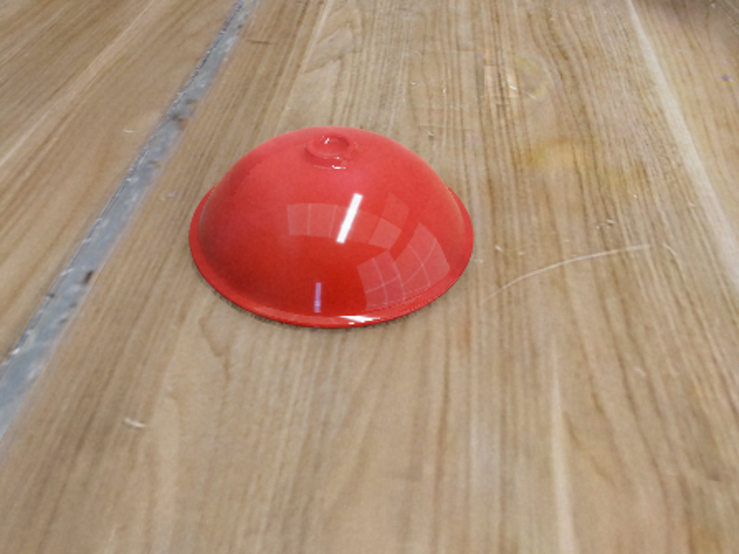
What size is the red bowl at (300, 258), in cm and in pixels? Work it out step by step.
True size ≈ 12.8 cm
Opposite edges: (246, 152), (408, 314)
Apparent size = √((408 - 246)² + (314 - 152)²) = 229 px
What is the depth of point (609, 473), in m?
0.299
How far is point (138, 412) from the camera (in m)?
0.328
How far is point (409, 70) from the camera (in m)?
0.593
